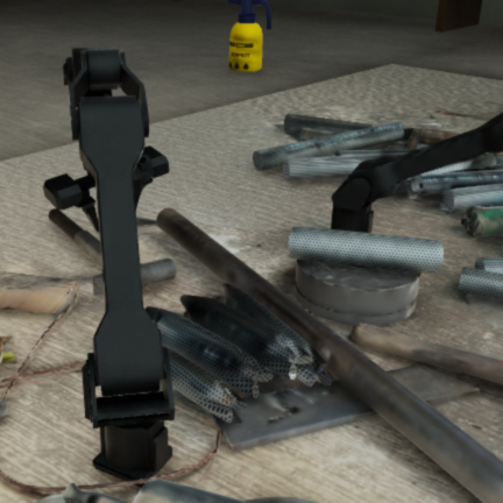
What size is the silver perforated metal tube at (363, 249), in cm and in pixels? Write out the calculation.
True size: about 21.9 cm
Edges: (288, 242), (442, 257)
Apparent size = sqrt((442 - 288)^2 + (257 - 242)^2) = 155 px
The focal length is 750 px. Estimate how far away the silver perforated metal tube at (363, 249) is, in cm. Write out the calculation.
Distance from the camera = focal length * true size / apparent size = 750 * 21.9 / 155 = 106.0 cm
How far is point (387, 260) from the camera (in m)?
1.095
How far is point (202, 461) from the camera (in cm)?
78.5
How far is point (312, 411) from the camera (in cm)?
89.0
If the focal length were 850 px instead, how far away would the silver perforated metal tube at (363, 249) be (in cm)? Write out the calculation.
Distance from the camera = focal length * true size / apparent size = 850 * 21.9 / 155 = 120.1 cm
